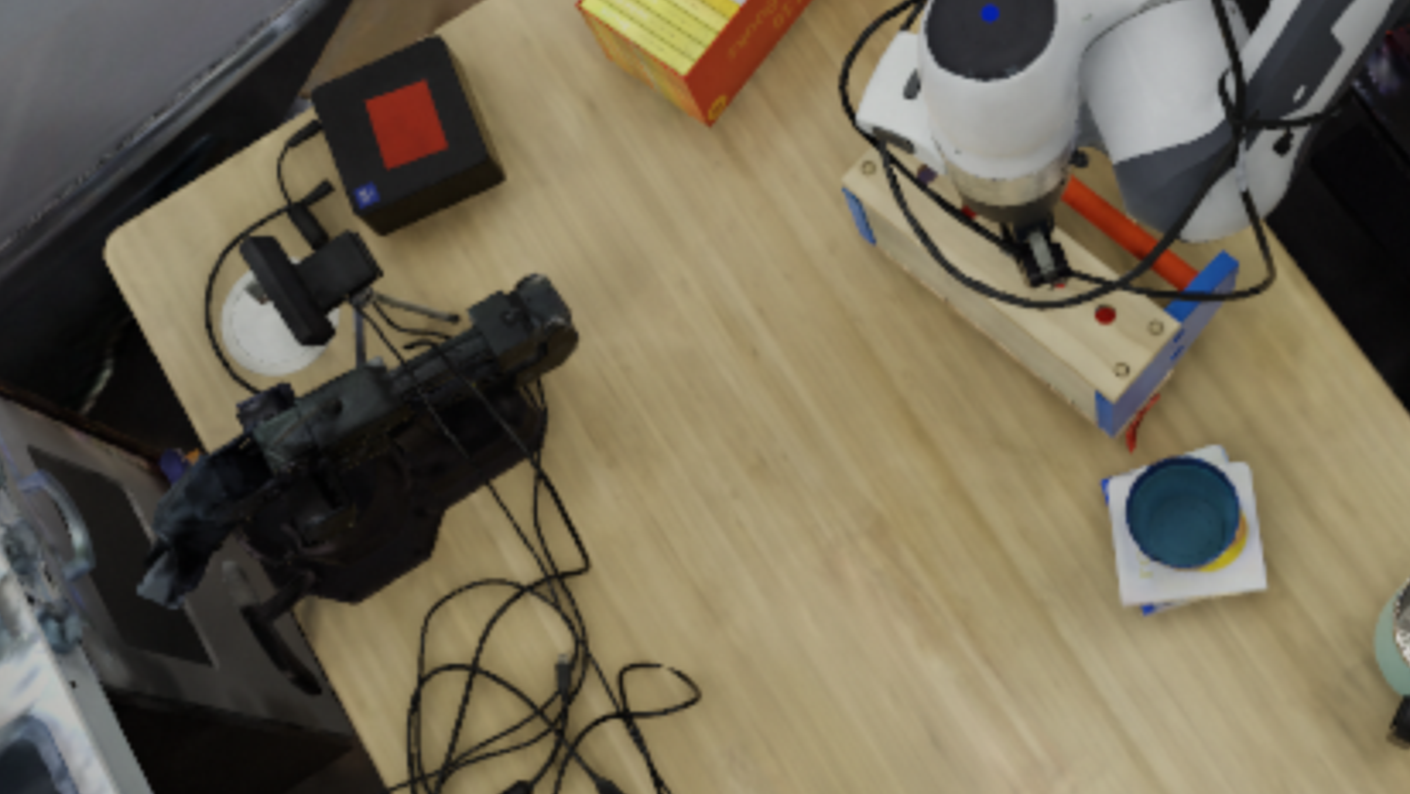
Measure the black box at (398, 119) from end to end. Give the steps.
Physical span: about 12.6 cm
Edge pixels: (373, 61), (439, 211)
Apparent span = sqrt((439 - 373)^2 + (211 - 61)^2) = 164 px
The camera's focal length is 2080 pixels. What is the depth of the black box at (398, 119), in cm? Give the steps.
Distance from the camera = focal length * physical span / apparent span = 2080 * 12.6 / 164 = 159.8 cm
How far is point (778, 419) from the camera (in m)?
1.53
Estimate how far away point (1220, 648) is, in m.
1.45
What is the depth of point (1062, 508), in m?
1.49
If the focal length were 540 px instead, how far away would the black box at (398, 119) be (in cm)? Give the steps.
Distance from the camera = focal length * physical span / apparent span = 540 * 12.6 / 164 = 41.5 cm
